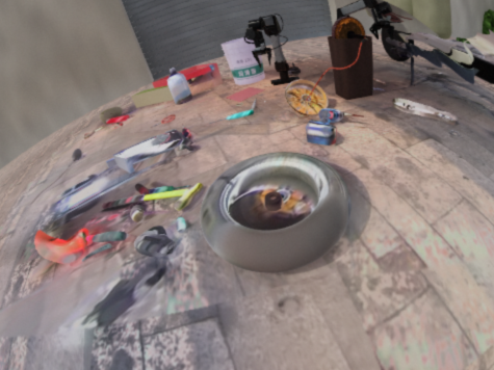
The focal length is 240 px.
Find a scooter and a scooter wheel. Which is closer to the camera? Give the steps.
Scooter: at (410, 0), depth ≈ 89.7 cm
Scooter wheel: at (266, 207), depth ≈ 63.4 cm
Depths: 63.4 < 89.7
Answer: scooter wheel
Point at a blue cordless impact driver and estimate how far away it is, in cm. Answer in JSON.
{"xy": [319, 127], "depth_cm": 81.6}
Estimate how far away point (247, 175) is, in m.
0.71
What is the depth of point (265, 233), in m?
0.52
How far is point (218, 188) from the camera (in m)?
0.67
